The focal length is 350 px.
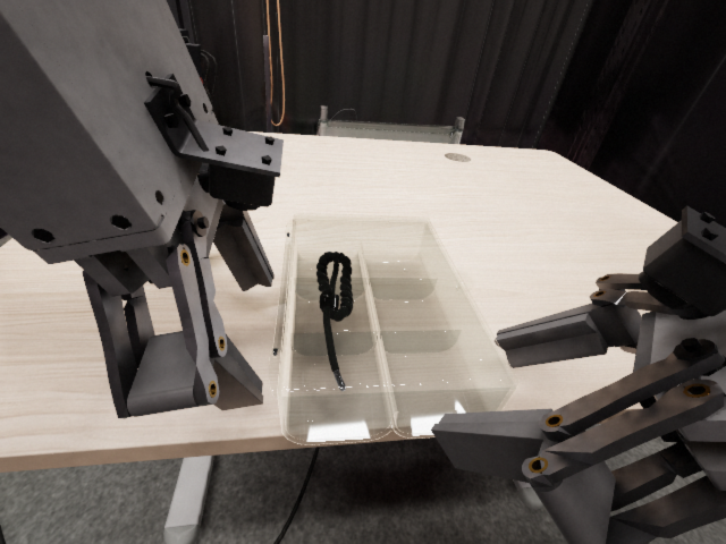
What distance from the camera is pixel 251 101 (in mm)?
1791

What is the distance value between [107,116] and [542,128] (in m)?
2.018

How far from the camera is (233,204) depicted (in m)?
0.142

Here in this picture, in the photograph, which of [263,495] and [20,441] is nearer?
[20,441]

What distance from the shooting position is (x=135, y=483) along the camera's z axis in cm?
71.7

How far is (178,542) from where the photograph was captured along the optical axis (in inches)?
24.71

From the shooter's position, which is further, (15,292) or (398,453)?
(398,453)

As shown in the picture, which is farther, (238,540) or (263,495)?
(263,495)

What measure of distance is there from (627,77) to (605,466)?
168.1cm

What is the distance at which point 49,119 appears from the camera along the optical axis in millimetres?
78

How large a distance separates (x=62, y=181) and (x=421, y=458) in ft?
2.911

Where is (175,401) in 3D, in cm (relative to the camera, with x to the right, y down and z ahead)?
(-6.6, 4.5, 12.1)

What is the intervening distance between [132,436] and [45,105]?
0.176m

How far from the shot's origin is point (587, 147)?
1.429 meters

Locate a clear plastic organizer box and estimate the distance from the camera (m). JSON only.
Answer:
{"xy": [435, 351], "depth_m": 0.187}

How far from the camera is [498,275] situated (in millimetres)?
344

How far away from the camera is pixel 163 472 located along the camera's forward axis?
739mm

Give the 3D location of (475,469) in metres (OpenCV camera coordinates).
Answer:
(0.051, 0.090, 0.156)
